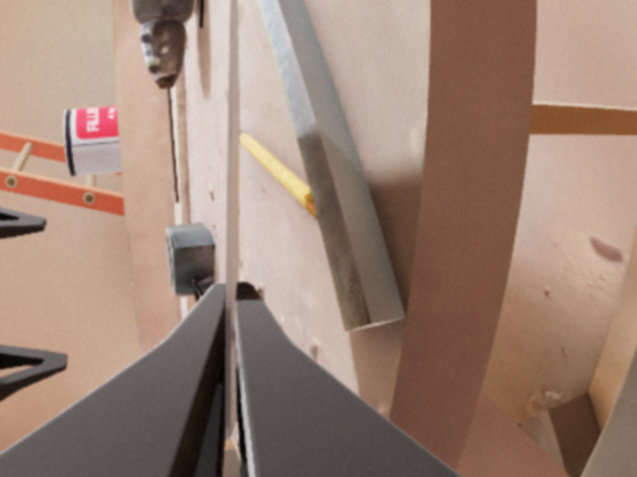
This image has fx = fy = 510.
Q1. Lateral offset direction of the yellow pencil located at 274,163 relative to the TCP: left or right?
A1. right

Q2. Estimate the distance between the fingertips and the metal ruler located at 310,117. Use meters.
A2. approximately 0.090 meters

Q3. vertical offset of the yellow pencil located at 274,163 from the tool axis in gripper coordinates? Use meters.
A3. 0.028 meters down

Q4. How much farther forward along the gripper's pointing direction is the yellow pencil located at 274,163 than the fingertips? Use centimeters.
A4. approximately 14.3 centimeters

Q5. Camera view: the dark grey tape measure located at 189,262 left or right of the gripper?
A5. left

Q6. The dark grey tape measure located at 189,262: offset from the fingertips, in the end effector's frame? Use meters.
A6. 0.050 meters left, 0.200 meters down and 0.311 meters forward

